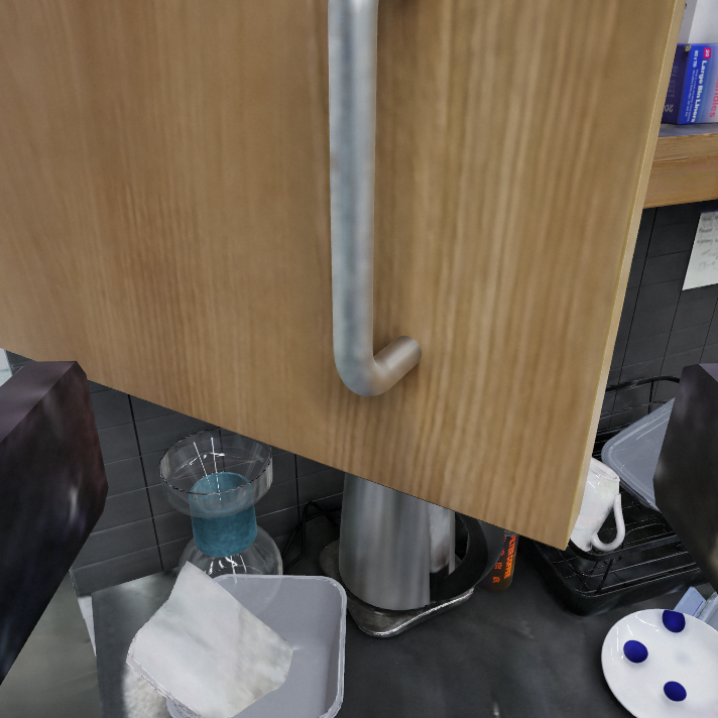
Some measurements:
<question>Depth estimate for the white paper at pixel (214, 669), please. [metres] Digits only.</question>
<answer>0.608</answer>
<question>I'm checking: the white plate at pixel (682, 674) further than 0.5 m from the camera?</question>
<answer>yes</answer>
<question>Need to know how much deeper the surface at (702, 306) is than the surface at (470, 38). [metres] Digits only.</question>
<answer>0.941</answer>
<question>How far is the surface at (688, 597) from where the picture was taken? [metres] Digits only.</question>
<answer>0.769</answer>
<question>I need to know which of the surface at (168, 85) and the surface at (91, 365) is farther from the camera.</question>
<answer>surface at (91, 365)</answer>
